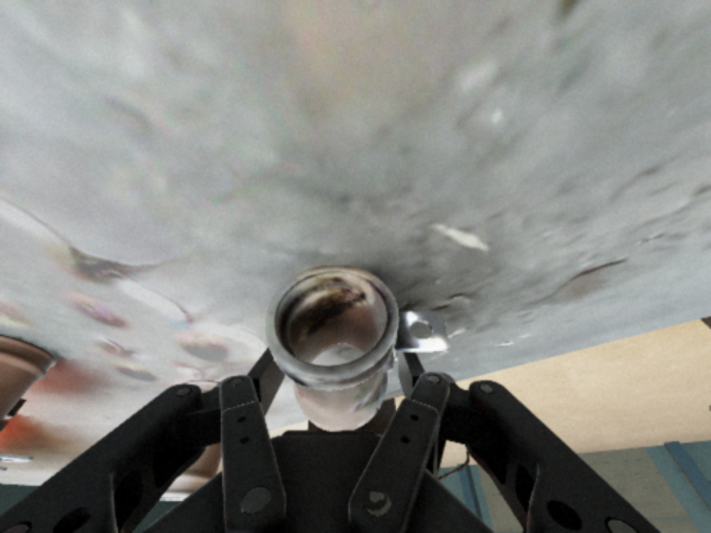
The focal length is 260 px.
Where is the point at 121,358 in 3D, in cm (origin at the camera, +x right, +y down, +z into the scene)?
(-18.4, 7.3, 20.4)

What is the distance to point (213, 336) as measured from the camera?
7.07 inches

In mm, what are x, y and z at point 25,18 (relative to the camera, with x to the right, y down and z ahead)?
(-84, -63, 66)

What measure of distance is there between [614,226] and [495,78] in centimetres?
9.0

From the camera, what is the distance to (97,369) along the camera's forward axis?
219mm

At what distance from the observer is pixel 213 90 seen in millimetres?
77

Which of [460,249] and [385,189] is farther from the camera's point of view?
[460,249]

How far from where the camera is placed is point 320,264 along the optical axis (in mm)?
129

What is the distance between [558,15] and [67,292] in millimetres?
240

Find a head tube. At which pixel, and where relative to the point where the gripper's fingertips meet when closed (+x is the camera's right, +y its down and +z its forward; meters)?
[347, 307], offset (0.004, -0.030, -0.014)

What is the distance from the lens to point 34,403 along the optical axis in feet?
0.89

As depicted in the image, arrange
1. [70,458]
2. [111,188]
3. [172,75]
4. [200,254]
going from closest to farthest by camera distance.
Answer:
[172,75], [111,188], [200,254], [70,458]

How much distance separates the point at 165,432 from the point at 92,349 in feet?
0.52

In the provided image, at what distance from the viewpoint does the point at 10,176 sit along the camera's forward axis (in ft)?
0.32

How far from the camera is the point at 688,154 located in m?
0.09

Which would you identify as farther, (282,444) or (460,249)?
(460,249)

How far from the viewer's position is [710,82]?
0.08 meters

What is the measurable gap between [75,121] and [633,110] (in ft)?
0.58
